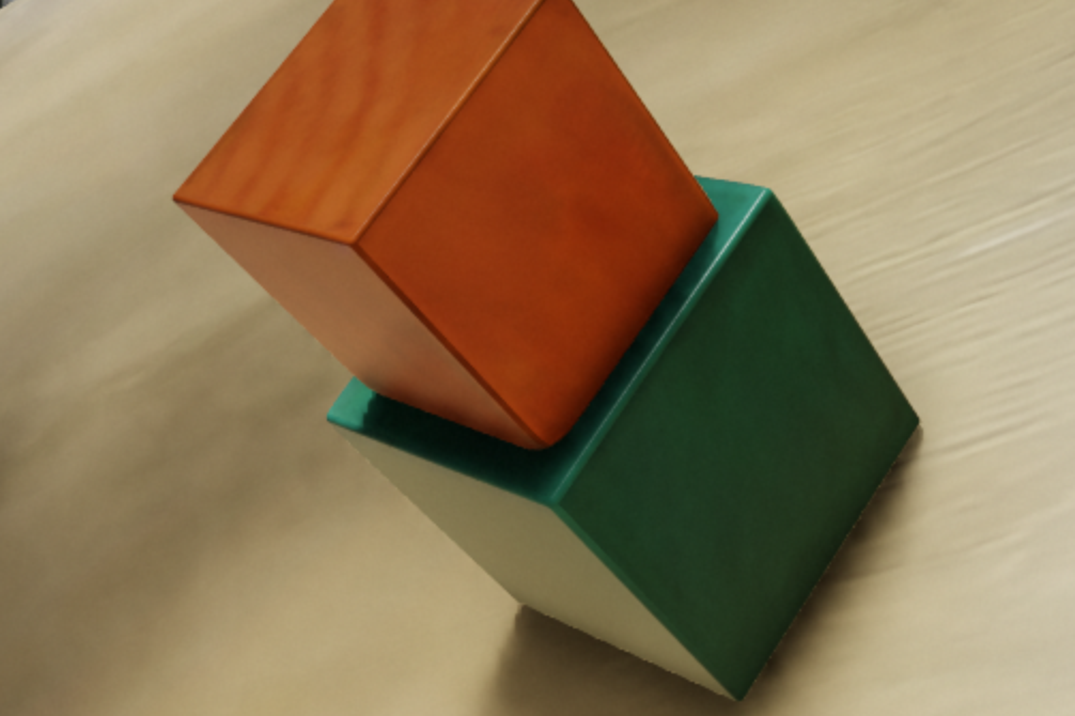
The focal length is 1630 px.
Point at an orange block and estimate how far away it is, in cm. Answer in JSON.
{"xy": [443, 281], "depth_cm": 17.7}
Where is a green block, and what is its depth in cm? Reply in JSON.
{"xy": [697, 552], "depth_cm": 21.1}
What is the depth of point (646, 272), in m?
0.198
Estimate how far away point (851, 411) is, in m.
0.225
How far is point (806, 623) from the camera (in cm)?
22.8
